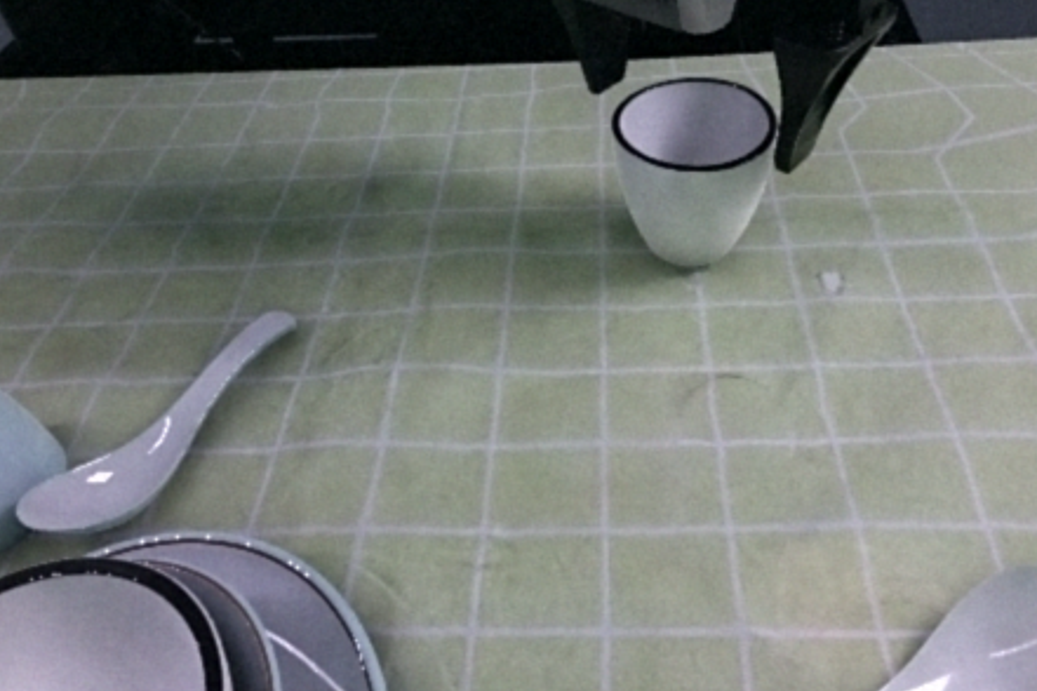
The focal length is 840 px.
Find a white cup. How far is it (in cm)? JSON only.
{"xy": [708, 184], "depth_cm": 36.7}
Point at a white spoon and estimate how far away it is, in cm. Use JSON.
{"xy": [981, 659], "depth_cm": 27.7}
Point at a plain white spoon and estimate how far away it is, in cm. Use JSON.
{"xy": [146, 461], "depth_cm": 36.1}
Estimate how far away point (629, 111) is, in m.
0.408
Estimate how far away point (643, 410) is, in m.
0.363
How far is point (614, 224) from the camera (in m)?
0.454
